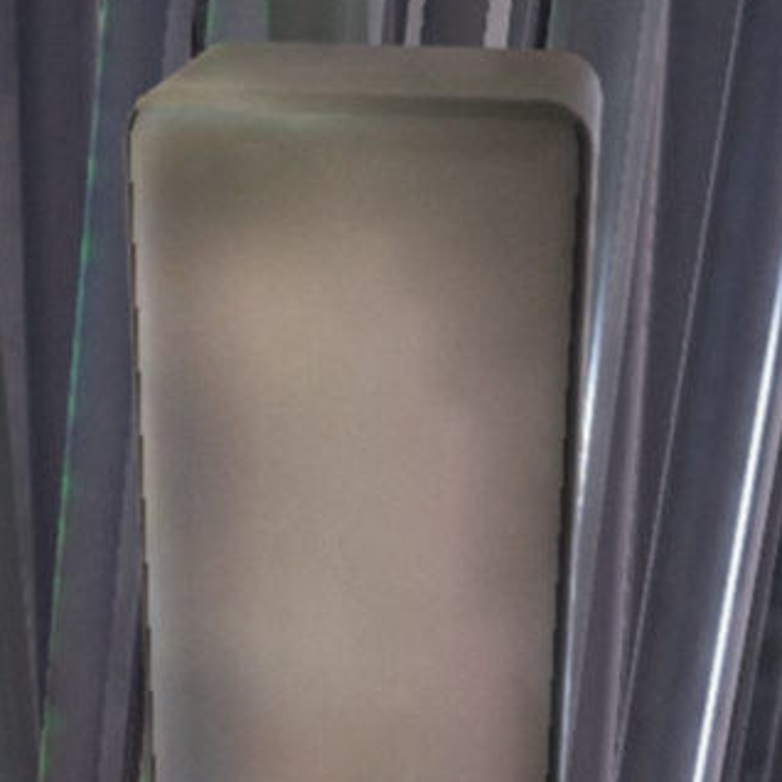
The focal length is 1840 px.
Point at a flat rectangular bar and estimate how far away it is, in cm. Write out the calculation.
Pixel: (409, 743)
Edge pixels: (140, 533), (577, 533)
Size in pixels = 577 - 140 = 437 px
True size ≈ 2.7 cm
Distance = focal length · true size / size in pixels = 1840 · 2.7 / 437 = 11.4 cm
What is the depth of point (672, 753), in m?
0.187
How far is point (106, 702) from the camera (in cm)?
23.7
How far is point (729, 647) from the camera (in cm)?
18.4
